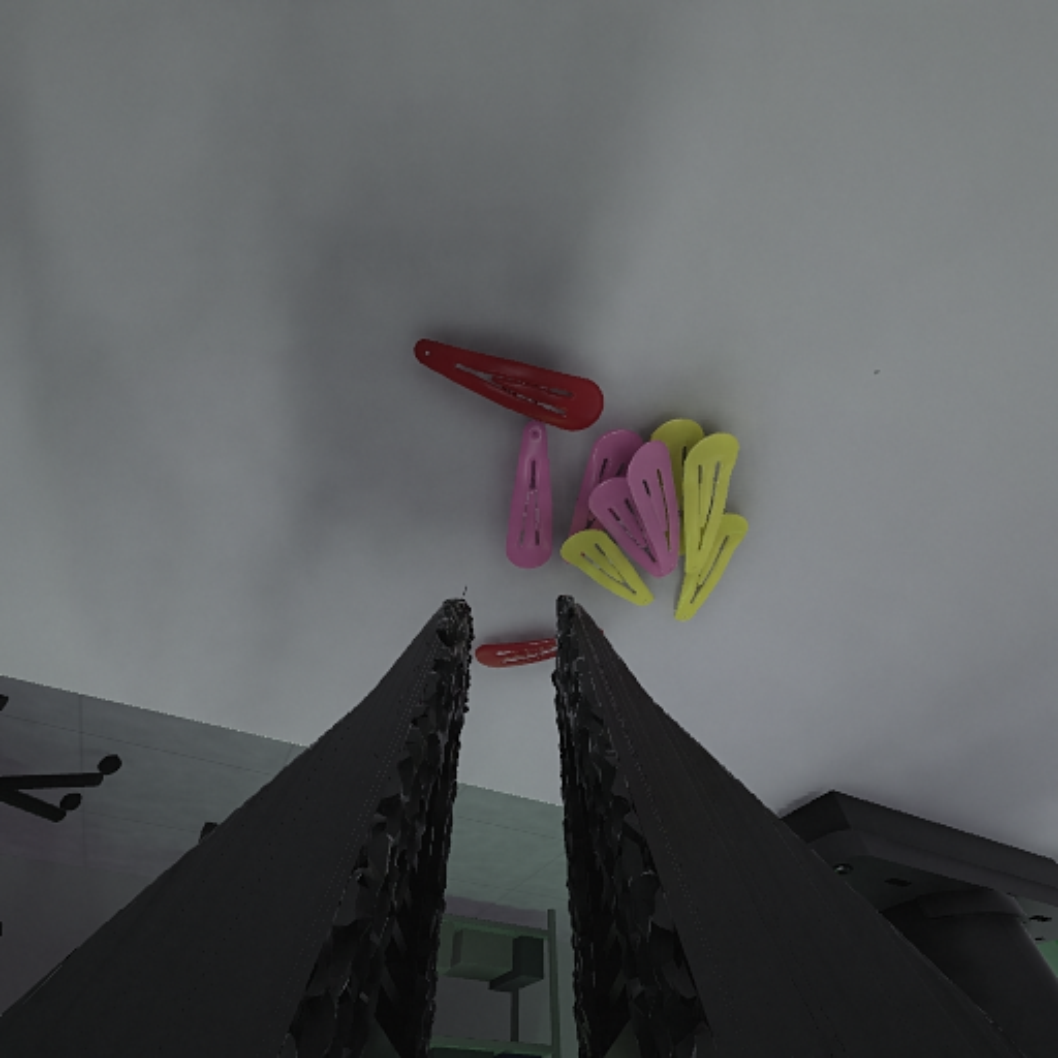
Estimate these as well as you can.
| object width the pink hair clip seen at column 527, row 556 (inches) | 0.4 |
| the red hair clip seen at column 592, row 403 end-to-end length (inches) | 1.6 |
| the red hair clip seen at column 592, row 403 est. width (inches) | 0.4 |
| lens-to-pink hair clip seen at column 527, row 556 distance (inches) | 5.4 |
| distance between the red hair clip seen at column 592, row 403 and the pink hair clip seen at column 527, row 556 (inches) | 1.9 |
